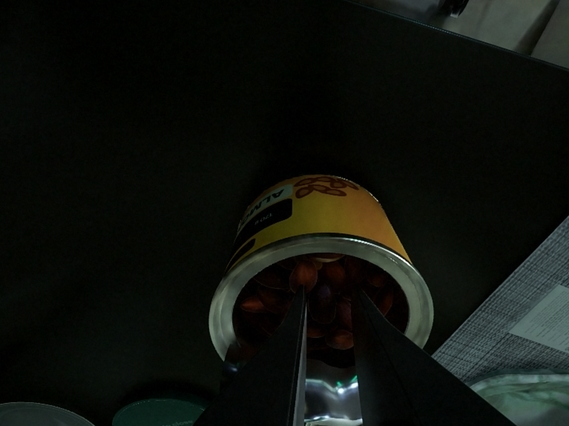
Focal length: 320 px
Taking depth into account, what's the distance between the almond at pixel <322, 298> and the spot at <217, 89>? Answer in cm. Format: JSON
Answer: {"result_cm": 10.0}
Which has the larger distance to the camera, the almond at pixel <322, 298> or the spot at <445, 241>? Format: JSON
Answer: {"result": "spot at <445, 241>"}
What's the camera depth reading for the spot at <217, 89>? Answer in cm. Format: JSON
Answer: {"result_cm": 14.2}
